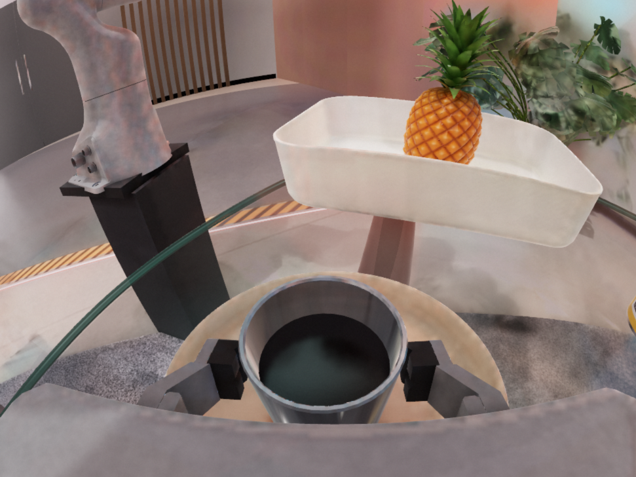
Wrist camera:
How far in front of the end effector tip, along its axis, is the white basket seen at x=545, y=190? Something like 148 mm.
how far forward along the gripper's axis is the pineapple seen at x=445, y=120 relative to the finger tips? 234 mm forward.
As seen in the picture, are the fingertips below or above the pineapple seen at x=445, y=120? In the picture, the fingertips are below the pineapple seen at x=445, y=120.
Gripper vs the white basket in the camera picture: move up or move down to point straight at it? Up, as the camera sees it.
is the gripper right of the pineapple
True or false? False
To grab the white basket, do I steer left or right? For the white basket, it's right.
